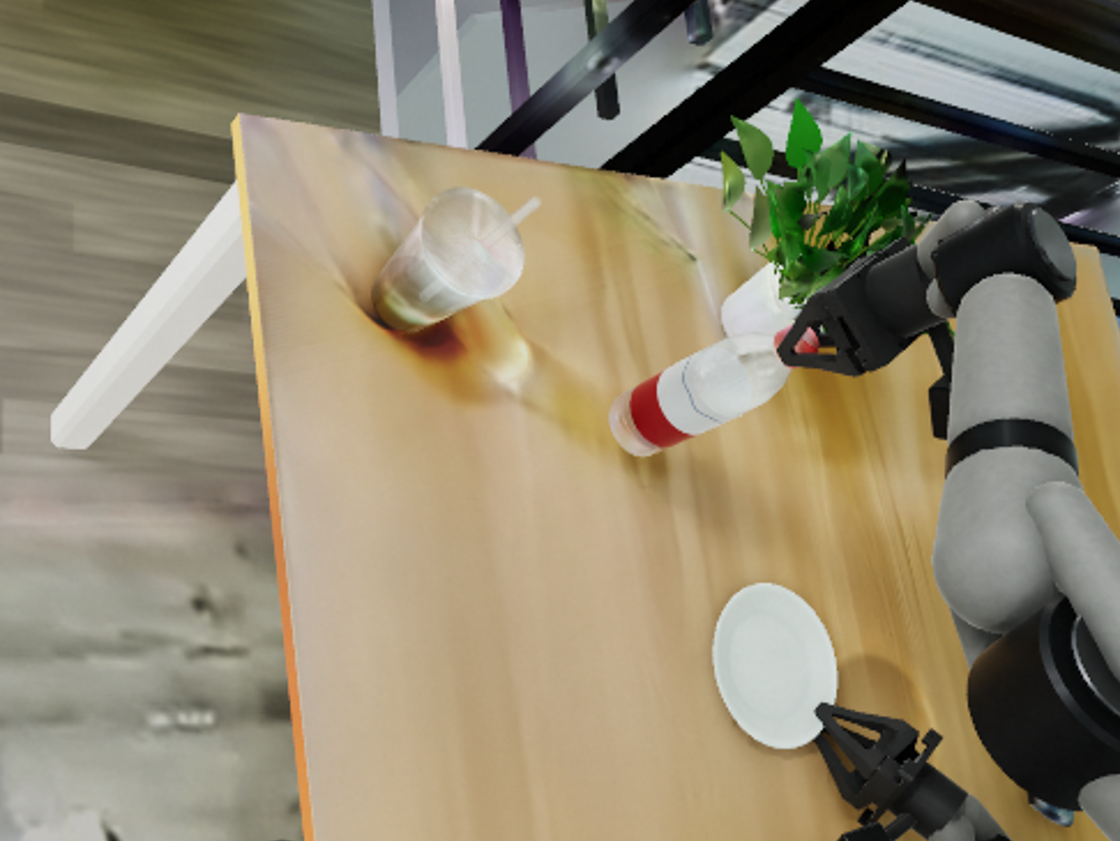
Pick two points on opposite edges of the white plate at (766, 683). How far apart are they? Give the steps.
True size ~ 15.2 cm
Opposite edges: (749, 587), (801, 746)
Apparent size = sqrt((801 - 749)**2 + (746 - 587)**2) = 167 px
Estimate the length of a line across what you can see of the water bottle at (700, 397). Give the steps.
True size ~ 6.1 cm
Opposite edges: (682, 360), (714, 426)
Apparent size = sqrt((714 - 682)**2 + (426 - 360)**2) = 73 px
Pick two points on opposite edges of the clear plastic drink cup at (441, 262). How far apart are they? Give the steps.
True size ~ 8.6 cm
Opposite edges: (405, 237), (490, 296)
Apparent size = sqrt((490 - 405)**2 + (296 - 237)**2) = 103 px
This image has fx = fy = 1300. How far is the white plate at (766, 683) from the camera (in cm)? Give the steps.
Distance = focal length * true size / apparent size = 1300 * 15.2 / 167 = 118.3 cm
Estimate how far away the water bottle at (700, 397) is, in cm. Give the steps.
Distance = focal length * true size / apparent size = 1300 * 6.1 / 73 = 108.6 cm
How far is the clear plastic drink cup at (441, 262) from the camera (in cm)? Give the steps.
Distance = focal length * true size / apparent size = 1300 * 8.6 / 103 = 108.5 cm
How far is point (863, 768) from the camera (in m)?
1.16
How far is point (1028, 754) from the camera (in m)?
0.58
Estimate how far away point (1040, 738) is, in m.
0.58
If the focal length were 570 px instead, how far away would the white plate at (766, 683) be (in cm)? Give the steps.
Distance = focal length * true size / apparent size = 570 * 15.2 / 167 = 51.9 cm
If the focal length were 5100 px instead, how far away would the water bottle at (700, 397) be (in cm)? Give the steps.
Distance = focal length * true size / apparent size = 5100 * 6.1 / 73 = 426.2 cm
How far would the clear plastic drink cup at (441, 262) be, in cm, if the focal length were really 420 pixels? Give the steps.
Distance = focal length * true size / apparent size = 420 * 8.6 / 103 = 35.1 cm
